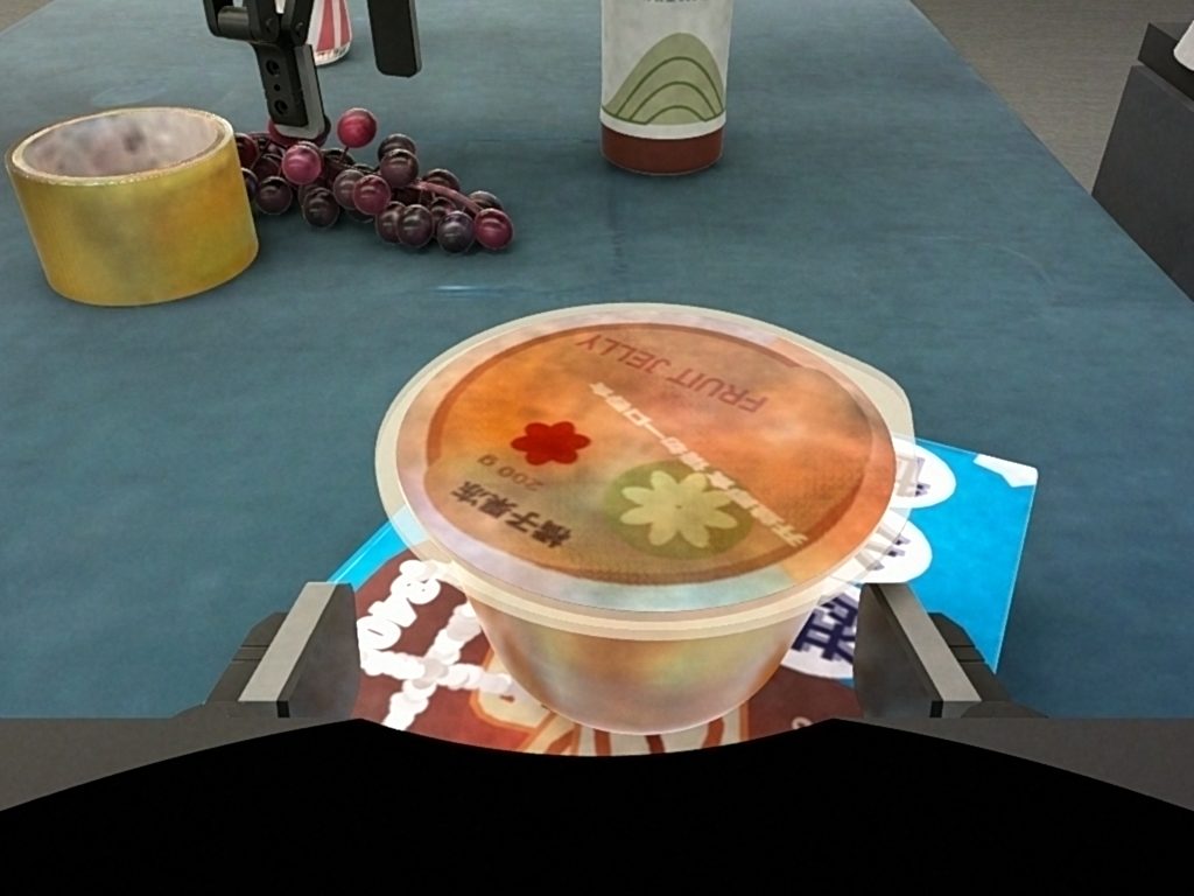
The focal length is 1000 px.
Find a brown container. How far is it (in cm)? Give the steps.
Position in the image: (674, 127)
Opposite edges: (601, 86), (725, 87)
Size in the image = √((725 - 601)² + (87 - 86)²) = 124 px
Physical size ≈ 6.4 cm
Depth = focal length · physical size / size in the image = 1000 · 6.4 / 124 = 51.6 cm
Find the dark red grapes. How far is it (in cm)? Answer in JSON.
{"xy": [267, 170], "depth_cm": 49.9}
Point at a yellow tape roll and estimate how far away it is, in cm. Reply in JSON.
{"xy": [190, 231], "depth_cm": 41.6}
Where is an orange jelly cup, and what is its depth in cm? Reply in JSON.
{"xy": [695, 551], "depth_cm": 14.9}
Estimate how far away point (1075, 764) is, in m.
0.016
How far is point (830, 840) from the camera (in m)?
0.018
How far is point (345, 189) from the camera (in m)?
0.465
